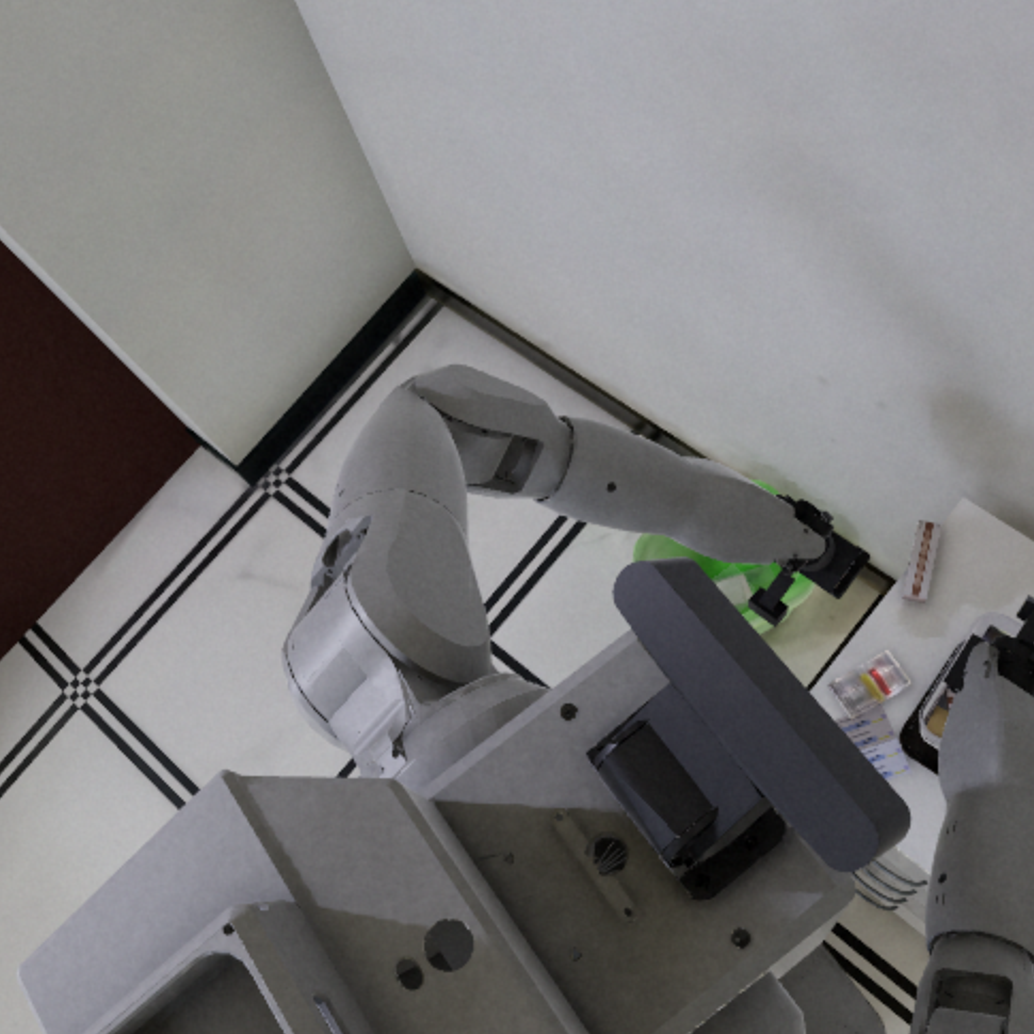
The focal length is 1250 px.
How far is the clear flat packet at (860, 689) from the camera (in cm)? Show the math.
Real span ≈ 9.2 cm
Opposite edges: (840, 702), (899, 667)
Span in the image = √((899 - 840)² + (702 - 667)²) = 69 px
Depth = focal length × real span / span in the image = 1250 × 9.2 / 69 = 166.7 cm
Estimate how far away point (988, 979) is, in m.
1.060
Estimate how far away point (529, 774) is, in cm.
68.4
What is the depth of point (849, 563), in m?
1.500
